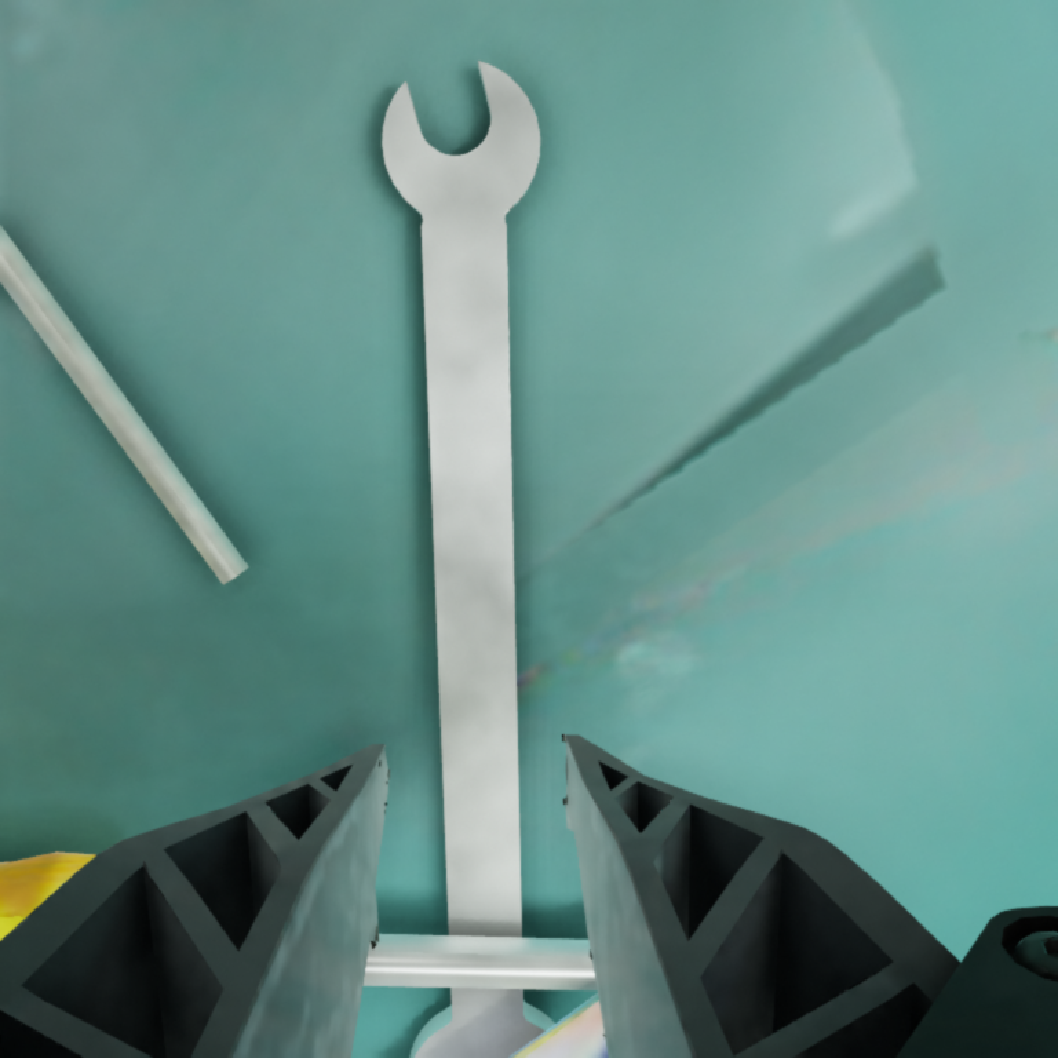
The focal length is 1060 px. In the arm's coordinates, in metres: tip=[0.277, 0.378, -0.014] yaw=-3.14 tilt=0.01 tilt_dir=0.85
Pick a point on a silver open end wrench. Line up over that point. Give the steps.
Silver open end wrench: at (488, 818)
Where the gripper would land: (481, 762)
Gap right in the picture ~ 0.001 m
Gap up in the picture ~ -0.007 m
Picture right, in the arm's axes = (cos(yaw), sin(yaw)) = (cos(-3.14), sin(-3.14)) = (-1.000, -0.002)
Picture up, in the arm's axes = (-sin(yaw), cos(yaw)) = (0.002, -1.000)
Move = gap right * picture right + gap up * picture up = 0.001 * (-1.000, -0.002) + (-0.007) * (0.002, -1.000) = (-0.001, 0.007) m
Goal = tip + move = (0.277, 0.378) + (-0.001, 0.007) = (0.276, 0.385) m
Length of the move = sqrt((-0.001)**2 + 0.007**2) = 0.007 m
Lined up already (within 0.02 m)? 0.007 < 0.02, so yes
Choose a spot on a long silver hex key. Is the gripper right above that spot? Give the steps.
Long silver hex key: at (132, 424)
Where the gripper would land: (481, 762)
Gap right in the picture ~ -0.040 m
Gap up in the picture ~ 0.043 m
Picture right, in the arm's axes = (cos(yaw), sin(yaw)) = (cos(-3.14), sin(-3.14)) = (-1.000, -0.002)
Picture up, in the arm's axes = (-sin(yaw), cos(yaw)) = (0.002, -1.000)
Move = gap right * picture right + gap up * picture up = -0.040 * (-1.000, -0.002) + 0.043 * (0.002, -1.000) = (0.040, -0.043) m
Goal = tip + move = (0.277, 0.378) + (0.040, -0.043) = (0.317, 0.335) m
Length of the move = sqrt(0.040**2 + (-0.043)**2) = 0.059 m
Lined up (within 0.02 m)? 0.059 >= 0.02, so no
